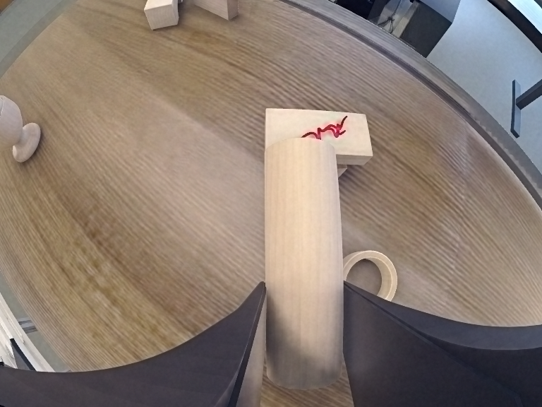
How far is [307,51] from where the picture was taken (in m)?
0.209

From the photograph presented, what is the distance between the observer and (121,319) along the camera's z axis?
0.150 metres

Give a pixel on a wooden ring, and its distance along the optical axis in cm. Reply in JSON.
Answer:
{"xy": [392, 283], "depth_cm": 15.2}

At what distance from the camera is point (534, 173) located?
18.8 cm

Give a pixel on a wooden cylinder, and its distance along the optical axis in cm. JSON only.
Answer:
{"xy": [293, 325], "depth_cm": 7.9}

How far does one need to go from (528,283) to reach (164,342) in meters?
0.354

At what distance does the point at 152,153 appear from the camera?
7.03 inches

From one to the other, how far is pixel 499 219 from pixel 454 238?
0.073 metres

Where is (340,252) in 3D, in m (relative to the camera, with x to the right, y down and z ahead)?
(0.025, 0.018, 0.090)

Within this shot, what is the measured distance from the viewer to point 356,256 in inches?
6.08

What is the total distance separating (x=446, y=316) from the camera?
16.2 cm

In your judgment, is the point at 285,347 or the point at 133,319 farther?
the point at 133,319

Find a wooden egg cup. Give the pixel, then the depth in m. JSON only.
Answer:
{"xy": [10, 113], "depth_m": 0.129}

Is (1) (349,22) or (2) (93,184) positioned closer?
(2) (93,184)

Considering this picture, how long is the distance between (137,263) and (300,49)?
225 millimetres

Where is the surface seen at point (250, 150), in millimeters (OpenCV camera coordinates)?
(-15, -38, 183)

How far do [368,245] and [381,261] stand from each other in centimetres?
1.8

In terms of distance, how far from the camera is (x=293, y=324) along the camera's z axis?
79 mm

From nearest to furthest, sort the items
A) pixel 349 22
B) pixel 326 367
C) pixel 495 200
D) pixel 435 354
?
1. pixel 435 354
2. pixel 326 367
3. pixel 495 200
4. pixel 349 22

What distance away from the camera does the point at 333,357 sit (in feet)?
0.256
